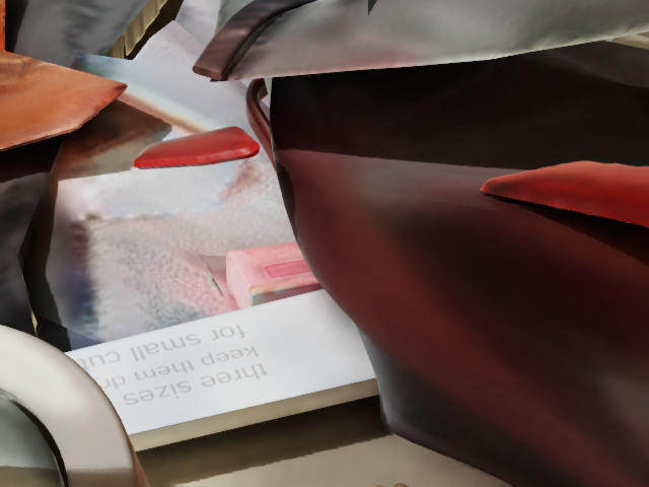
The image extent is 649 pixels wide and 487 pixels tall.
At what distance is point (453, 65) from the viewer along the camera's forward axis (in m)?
0.158

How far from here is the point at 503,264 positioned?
4.37 inches

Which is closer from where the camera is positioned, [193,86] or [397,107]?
[397,107]

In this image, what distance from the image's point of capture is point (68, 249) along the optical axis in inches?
9.42

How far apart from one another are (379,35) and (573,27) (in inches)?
1.14

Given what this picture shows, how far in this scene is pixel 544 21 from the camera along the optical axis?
0.304ft

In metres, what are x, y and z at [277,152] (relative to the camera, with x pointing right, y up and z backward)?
(-0.008, 0.016, -0.129)

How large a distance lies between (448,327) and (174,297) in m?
0.128

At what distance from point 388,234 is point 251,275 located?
0.106m

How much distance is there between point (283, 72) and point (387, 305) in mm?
49

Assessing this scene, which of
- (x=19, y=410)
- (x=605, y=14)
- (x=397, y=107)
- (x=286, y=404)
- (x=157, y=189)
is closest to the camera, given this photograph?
(x=605, y=14)

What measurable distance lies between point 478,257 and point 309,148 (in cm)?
3.6

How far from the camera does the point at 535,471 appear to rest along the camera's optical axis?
18.2cm

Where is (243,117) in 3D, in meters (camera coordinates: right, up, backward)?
(-0.030, 0.046, -0.266)

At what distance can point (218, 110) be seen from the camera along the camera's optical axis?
26.6 centimetres

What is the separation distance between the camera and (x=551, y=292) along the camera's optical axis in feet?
0.361

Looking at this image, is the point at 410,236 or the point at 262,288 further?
the point at 262,288

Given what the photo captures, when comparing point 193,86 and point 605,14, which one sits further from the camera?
point 193,86

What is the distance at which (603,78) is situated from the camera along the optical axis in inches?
6.34

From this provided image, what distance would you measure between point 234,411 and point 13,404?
3.39 inches

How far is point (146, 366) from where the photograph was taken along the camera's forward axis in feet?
0.643

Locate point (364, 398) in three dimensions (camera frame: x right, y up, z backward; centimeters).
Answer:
(1.3, -5.1, -23.7)

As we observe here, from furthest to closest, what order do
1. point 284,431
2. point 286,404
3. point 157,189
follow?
point 157,189
point 284,431
point 286,404
